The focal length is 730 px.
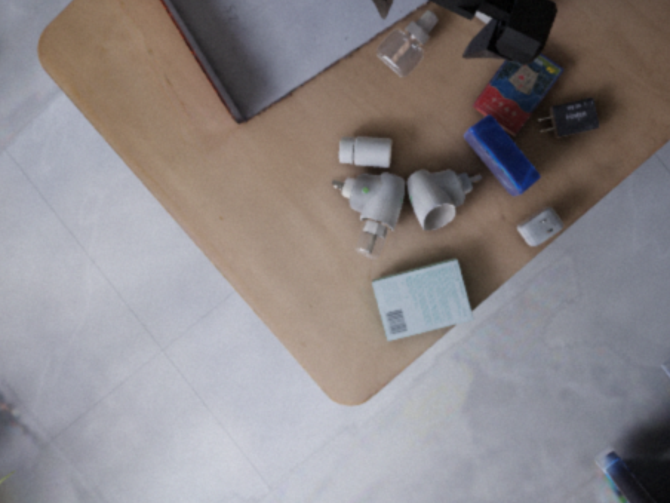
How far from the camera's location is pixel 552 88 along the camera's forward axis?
2.718 ft

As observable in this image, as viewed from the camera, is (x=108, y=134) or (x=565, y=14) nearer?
(x=565, y=14)

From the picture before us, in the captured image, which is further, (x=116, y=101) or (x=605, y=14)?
(x=116, y=101)

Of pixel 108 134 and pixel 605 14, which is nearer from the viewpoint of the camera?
pixel 605 14

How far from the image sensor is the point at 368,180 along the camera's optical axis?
32.26 inches

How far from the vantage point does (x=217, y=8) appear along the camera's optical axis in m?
0.86

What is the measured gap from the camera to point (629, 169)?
82.4cm

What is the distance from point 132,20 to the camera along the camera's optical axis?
876mm

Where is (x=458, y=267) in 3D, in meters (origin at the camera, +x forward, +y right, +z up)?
(0.819, 0.139, -0.018)

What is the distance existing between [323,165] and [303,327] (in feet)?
0.64

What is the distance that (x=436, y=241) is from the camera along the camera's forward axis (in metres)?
0.85

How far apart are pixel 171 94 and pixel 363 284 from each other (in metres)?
0.32

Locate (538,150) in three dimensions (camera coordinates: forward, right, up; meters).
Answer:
(0.834, 0.233, 0.115)

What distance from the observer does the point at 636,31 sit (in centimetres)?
81.5

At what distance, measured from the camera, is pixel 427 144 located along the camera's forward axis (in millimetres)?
847

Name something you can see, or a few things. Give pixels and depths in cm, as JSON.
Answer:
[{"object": "white plug-in vaporizer", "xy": [430, 202], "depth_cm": 79.1}, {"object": "black charger plug", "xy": [572, 112], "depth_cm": 80.6}, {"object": "white pill bottle", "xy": [374, 153], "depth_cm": 82.1}, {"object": "blue plastic box", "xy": [501, 146], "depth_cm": 78.1}, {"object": "carton box", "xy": [424, 301], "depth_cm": 82.5}, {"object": "white charger plug", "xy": [537, 221], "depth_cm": 79.7}]

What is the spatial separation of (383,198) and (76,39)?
0.42 m

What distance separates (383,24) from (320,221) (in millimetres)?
240
